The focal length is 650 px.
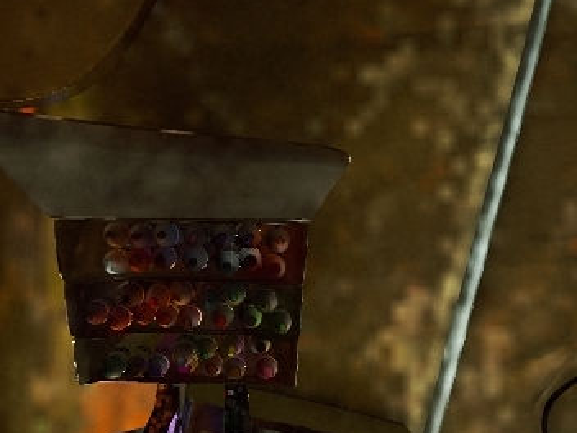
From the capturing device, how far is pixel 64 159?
13.3 cm

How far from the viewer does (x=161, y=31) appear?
0.990 feet

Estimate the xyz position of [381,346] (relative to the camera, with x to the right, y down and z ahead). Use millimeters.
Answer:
(44, 63, 310)

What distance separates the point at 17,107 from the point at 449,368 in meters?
0.23

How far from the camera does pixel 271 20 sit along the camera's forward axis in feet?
1.00

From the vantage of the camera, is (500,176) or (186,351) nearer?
(186,351)

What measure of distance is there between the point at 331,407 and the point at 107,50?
188mm

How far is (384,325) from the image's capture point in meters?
0.31

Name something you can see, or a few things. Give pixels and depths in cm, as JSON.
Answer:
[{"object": "white hanger", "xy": [508, 130], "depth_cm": 30.7}]

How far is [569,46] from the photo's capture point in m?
0.32

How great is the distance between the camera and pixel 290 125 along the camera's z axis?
0.31 metres

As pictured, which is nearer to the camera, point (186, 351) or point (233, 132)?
point (186, 351)

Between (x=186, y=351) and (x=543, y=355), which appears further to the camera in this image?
(x=543, y=355)

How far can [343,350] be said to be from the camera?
0.31 m

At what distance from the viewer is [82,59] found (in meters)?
0.28

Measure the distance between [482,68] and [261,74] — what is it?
101mm

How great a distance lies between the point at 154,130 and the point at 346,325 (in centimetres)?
21.2

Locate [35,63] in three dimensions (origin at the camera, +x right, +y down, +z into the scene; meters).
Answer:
(-0.108, -0.064, 0.279)
